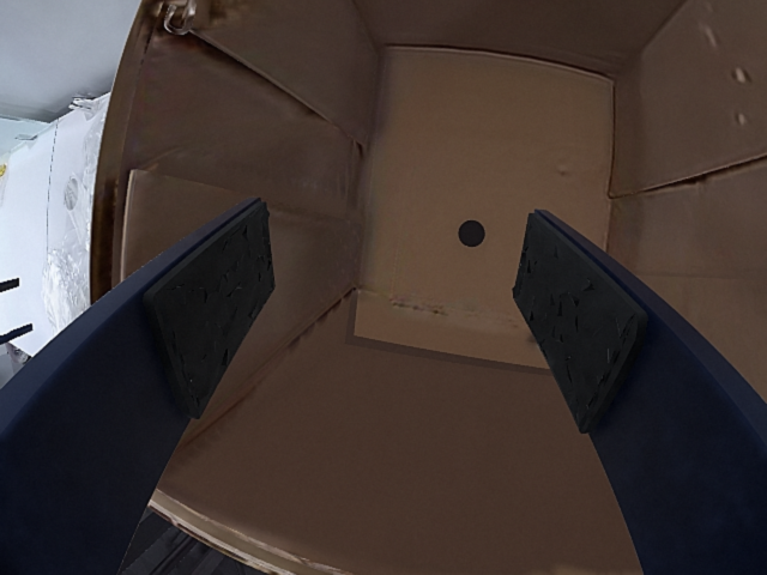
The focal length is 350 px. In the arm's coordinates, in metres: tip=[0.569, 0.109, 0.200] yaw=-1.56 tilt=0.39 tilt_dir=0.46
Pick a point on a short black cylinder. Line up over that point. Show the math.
Short black cylinder: at (471, 232)
Going straight down, the gripper lands at: (440, 245)
Offset right in the image ≈ 0.032 m
Offset up in the image ≈ 0.014 m
Image right, in the arm's axes = (cos(yaw), sin(yaw)) = (cos(-1.56), sin(-1.56)) = (0.011, -1.000)
Image up, in the arm's axes = (-sin(yaw), cos(yaw)) = (1.000, 0.011)
Move = offset right × image right + offset up × image up = 0.032 × (0.011, -1.000) + 0.014 × (1.000, 0.011) = (0.014, -0.032) m
Goal = tip + move = (0.569, 0.109) + (0.014, -0.032) = (0.583, 0.077) m
Distance to move = √(0.014² + (-0.032)²) = 0.035 m
Lined up already (within 0.02 m)? 0.035 ≥ 0.02, so no
